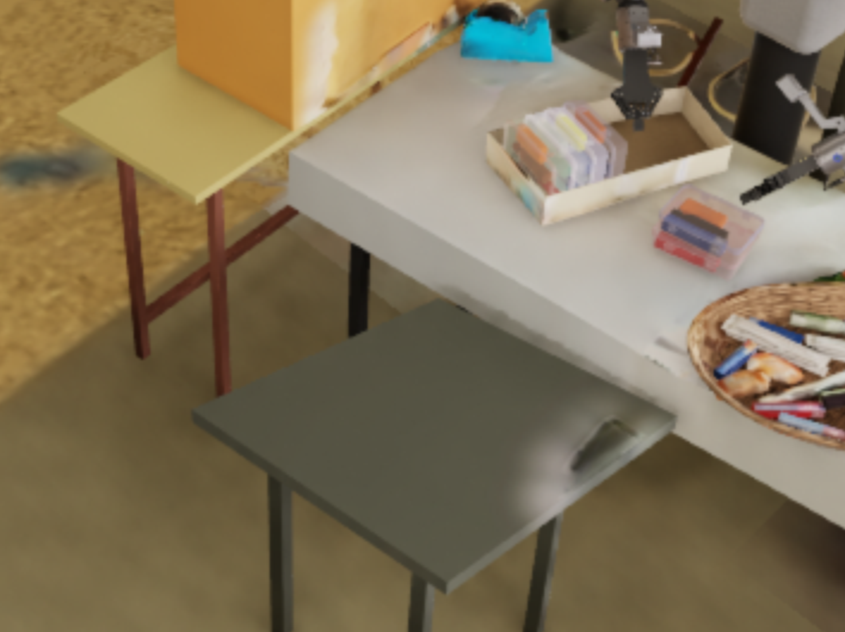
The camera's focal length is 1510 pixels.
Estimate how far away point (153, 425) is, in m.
3.118
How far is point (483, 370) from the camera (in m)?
2.470
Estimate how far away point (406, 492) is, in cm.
226.4
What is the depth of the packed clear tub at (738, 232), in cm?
256.9
